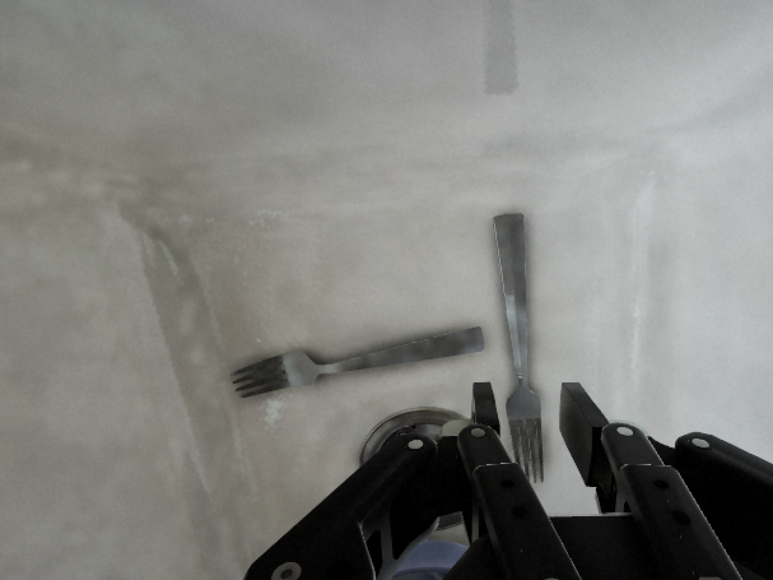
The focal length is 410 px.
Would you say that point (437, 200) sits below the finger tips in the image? No.
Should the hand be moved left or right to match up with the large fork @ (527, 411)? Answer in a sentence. For alignment with the large fork @ (527, 411), the direction of travel is right.
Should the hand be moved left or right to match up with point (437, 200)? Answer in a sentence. For alignment with point (437, 200), the direction of travel is left.
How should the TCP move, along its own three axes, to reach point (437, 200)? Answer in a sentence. The fingertips will meet point (437, 200) after a gripper-frame move of 3.8 cm left, 8.4 cm up and 13.3 cm forward.
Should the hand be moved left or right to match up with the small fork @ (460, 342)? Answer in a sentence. For alignment with the small fork @ (460, 342), the direction of travel is left.
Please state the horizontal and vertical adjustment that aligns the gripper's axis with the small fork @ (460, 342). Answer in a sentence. The sideways and vertical offset from the gripper's axis to the small fork @ (460, 342) is 2.2 cm left and 1.6 cm down.
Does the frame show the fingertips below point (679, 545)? No.
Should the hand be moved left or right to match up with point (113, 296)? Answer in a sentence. For alignment with point (113, 296), the direction of travel is left.
